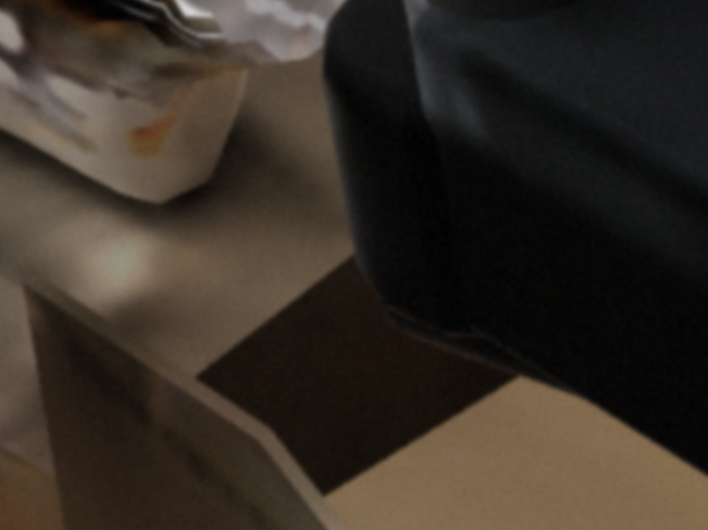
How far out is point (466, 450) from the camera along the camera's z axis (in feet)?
3.45

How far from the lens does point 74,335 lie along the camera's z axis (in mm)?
997

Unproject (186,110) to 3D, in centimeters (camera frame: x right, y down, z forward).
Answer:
(-3.0, -2.7, 106.9)

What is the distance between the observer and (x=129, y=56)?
3.436 feet

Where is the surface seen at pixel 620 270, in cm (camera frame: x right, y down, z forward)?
(2.1, 0.0, 48.3)

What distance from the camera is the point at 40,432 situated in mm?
1063

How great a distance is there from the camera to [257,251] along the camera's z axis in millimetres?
1093

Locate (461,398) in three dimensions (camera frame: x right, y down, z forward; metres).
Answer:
(0.020, 0.025, 1.129)

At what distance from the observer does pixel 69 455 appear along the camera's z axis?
3.348 feet

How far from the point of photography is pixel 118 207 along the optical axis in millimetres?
1110

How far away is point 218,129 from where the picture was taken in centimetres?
108.8

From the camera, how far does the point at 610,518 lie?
1033 mm
